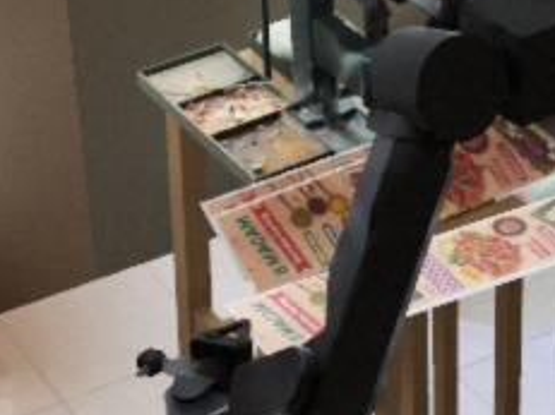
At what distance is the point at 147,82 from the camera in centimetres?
323.7

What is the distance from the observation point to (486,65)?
7.713 feet

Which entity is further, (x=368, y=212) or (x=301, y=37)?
(x=301, y=37)

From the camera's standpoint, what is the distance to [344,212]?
2.923m

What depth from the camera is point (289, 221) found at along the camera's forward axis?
289.4 centimetres

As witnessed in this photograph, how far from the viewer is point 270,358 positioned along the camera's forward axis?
7.827ft

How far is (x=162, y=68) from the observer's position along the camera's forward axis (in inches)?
129.28

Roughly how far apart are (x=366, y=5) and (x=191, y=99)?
414 millimetres

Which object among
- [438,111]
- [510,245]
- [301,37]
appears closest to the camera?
[438,111]

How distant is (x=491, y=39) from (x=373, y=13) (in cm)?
51.7

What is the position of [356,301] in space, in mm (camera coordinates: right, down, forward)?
(86, 101, 2315)

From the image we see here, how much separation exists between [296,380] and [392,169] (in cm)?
25.2

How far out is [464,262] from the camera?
285.3 cm

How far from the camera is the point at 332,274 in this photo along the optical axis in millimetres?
2362

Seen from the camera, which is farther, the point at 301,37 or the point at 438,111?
the point at 301,37

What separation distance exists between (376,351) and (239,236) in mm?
569

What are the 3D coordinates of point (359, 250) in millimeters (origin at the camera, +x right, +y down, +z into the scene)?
(89, 47, 2325)
